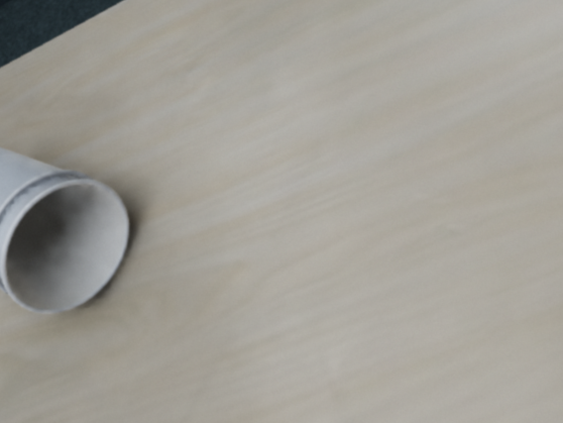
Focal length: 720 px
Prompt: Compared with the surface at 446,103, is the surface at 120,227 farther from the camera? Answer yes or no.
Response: yes

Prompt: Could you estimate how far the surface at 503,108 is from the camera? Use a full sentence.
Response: Looking through the camera, the surface at 503,108 is about 402 mm away.

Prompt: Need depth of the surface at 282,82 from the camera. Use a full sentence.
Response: In camera coordinates, the surface at 282,82 has a depth of 473 mm.

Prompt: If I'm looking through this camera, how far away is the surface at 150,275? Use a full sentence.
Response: The surface at 150,275 has a depth from the camera of 478 mm.

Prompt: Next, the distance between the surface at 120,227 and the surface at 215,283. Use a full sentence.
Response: Taking depth into account, the surface at 120,227 and the surface at 215,283 are 80 mm apart.

